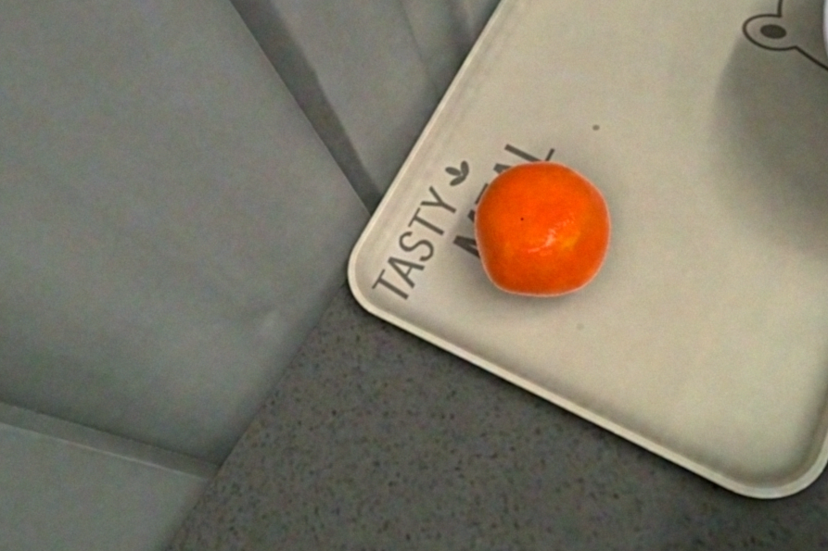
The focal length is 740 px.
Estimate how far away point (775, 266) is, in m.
0.406
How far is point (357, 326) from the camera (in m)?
0.456
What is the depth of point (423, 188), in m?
0.485
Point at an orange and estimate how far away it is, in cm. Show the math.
Location: (533, 226)
Edges: (474, 228), (610, 228)
Size in the image = 610 - 474 = 136 px
Physical size ≈ 7.2 cm
Distance = focal length * physical size / size in the image = 740 * 7.2 / 136 = 39.2 cm
